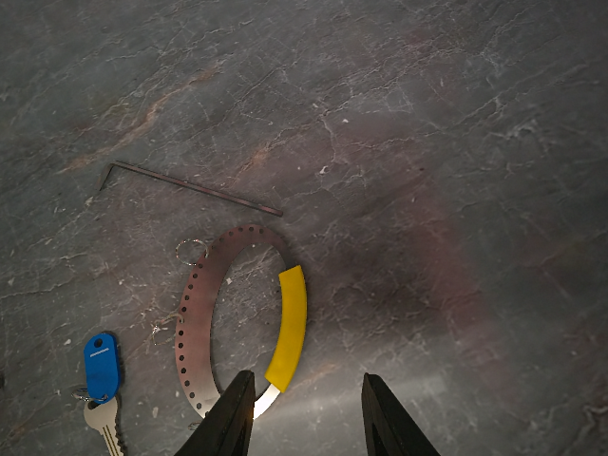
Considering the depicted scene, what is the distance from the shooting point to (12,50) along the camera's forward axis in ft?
0.815

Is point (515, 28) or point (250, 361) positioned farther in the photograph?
point (515, 28)

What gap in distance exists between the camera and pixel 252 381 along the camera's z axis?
0.282ft

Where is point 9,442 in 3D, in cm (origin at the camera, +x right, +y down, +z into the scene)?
(-21.3, 15.5, 17.1)

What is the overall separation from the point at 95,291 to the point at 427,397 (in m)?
0.255

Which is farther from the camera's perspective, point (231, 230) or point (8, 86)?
point (8, 86)

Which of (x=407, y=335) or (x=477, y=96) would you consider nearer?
(x=407, y=335)

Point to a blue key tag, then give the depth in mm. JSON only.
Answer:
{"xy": [108, 363], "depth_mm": 171}

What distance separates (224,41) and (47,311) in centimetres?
27.8

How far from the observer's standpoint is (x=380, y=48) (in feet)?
0.688

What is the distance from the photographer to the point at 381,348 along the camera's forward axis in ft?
0.529

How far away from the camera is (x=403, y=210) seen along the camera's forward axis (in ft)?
0.587

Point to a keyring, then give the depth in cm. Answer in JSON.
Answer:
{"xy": [291, 307], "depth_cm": 16.5}

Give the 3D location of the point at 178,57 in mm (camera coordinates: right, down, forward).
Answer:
(-121, -164, 227)

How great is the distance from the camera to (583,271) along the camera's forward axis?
16.0cm

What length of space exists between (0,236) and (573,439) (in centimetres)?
44.6

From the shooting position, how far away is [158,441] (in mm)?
162

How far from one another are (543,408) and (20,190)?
1.424 ft

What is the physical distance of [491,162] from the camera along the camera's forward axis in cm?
18.1

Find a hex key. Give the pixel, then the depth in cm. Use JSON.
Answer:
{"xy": [209, 191], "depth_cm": 19.1}
